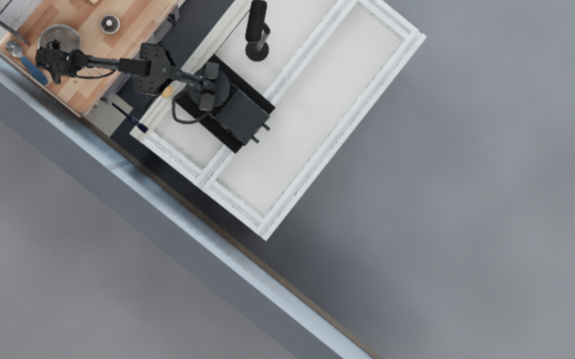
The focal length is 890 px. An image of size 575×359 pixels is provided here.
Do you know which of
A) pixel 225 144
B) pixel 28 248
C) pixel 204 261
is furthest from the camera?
pixel 28 248

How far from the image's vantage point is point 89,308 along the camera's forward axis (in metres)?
2.677

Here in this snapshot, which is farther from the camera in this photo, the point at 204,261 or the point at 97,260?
the point at 97,260

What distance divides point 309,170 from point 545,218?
975 mm

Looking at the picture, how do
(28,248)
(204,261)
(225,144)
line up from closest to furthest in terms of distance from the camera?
(204,261) → (225,144) → (28,248)

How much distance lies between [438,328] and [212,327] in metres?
0.699

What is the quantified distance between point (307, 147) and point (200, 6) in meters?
0.690

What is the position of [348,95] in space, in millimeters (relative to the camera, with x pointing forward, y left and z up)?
(2253, -154, 214)

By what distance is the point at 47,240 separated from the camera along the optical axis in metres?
2.656

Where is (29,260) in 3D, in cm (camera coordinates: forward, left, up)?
(265.3, 76.5, -24.0)

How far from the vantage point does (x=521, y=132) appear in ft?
9.166

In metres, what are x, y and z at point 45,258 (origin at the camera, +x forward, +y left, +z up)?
(2.658, 0.720, -0.235)

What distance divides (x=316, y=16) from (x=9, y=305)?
4.131ft

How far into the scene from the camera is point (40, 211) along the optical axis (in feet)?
8.696

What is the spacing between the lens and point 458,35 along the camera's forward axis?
2.761 m

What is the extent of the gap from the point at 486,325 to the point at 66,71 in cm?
159.0

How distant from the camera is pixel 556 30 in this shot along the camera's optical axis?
9.163ft

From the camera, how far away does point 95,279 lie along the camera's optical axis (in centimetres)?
267.6

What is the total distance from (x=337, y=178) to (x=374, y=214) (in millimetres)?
158

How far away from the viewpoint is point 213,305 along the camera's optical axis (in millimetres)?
2715

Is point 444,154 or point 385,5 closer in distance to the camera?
point 385,5

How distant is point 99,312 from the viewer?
2.681 metres

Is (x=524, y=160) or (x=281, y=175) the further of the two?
(x=524, y=160)
